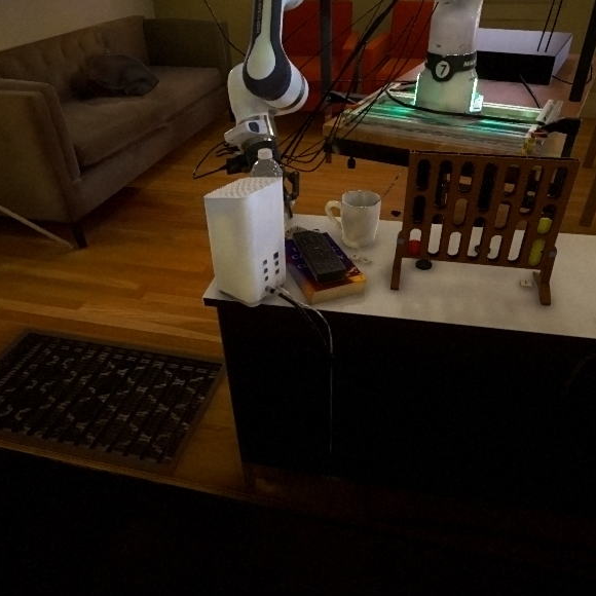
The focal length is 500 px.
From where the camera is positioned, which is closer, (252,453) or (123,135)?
(252,453)

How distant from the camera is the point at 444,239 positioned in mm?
883

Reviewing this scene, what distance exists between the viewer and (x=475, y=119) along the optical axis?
1256 millimetres

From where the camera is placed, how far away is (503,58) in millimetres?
1643

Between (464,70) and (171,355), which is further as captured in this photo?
(171,355)

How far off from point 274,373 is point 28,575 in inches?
29.32

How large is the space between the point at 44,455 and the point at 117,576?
422 mm

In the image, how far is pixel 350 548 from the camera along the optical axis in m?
1.16

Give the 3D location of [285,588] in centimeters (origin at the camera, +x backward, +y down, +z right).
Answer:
(-109.6, 63.6, -2.8)

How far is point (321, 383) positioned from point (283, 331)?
146mm

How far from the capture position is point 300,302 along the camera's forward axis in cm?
88.5

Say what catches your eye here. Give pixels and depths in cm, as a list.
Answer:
- white mug [352,229]: 101.3 cm
- white router box [249,257]: 82.5 cm
- brown game rack [448,210]: 84.9 cm

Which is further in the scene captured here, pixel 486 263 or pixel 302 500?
pixel 302 500

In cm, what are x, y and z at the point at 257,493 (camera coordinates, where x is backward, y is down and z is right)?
(-128.1, 50.1, -10.3)

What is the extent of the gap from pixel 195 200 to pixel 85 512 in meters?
1.78

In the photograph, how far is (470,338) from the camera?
0.86 metres

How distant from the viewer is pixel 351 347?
92.8cm

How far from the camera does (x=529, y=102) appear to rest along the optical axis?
4.868 feet
